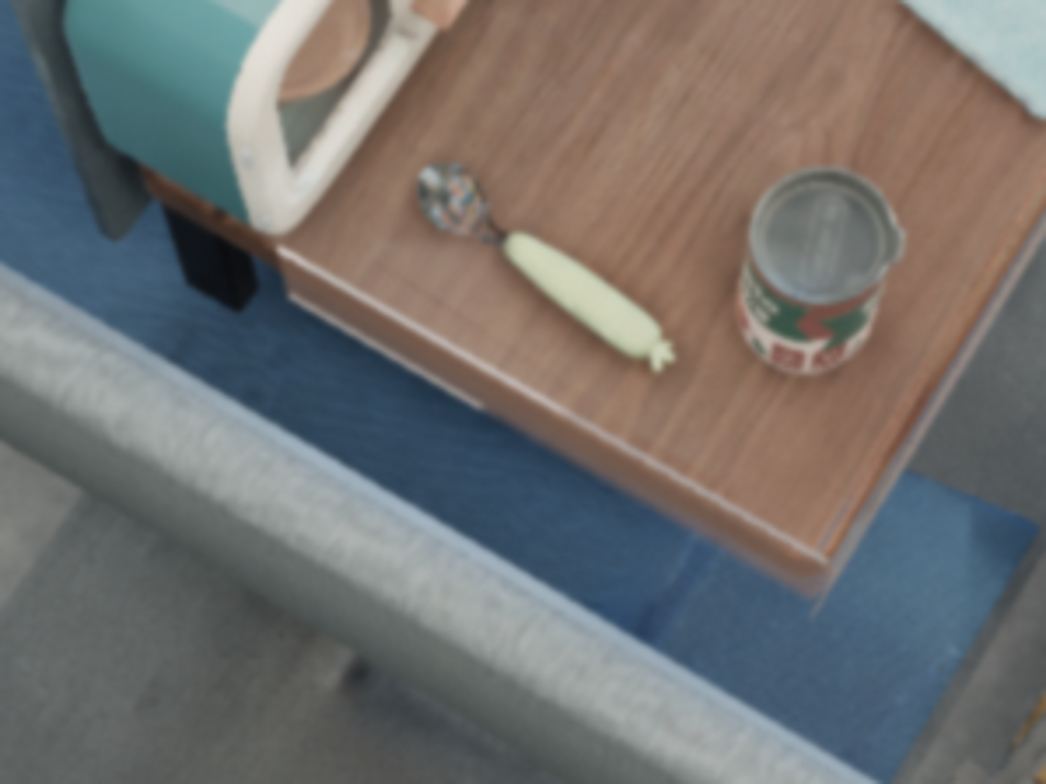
the tomato sauce can span across:
6.5 cm
the yellow green toy vegetable at <561, 281> ↔ the tomato sauce can at <813, 225> distance:
12.8 cm
the tomato sauce can z distance from camera:
112.4 cm
